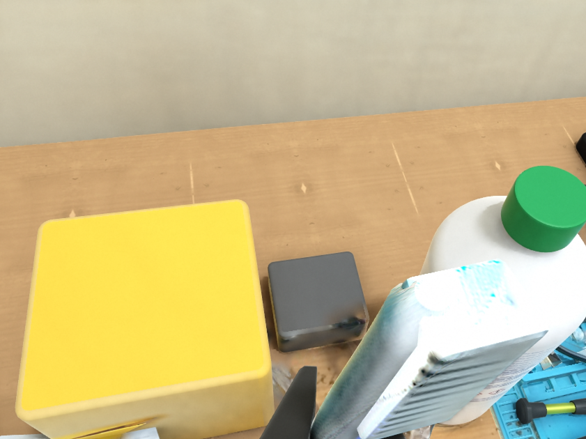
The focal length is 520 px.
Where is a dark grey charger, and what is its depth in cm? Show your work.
Pixel: (332, 305)
Opposite edges: (271, 308), (363, 293)
Apparent size = √((363 - 271)² + (308 - 293)²) = 93 px
Physical size ≈ 6.8 cm
Distance = focal length · physical size / apparent size = 520 · 6.8 / 93 = 38.0 cm
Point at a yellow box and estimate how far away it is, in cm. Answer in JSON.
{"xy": [190, 286], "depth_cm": 30.2}
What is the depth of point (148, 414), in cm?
28.8
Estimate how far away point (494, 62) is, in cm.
53.4
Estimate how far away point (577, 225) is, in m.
0.208
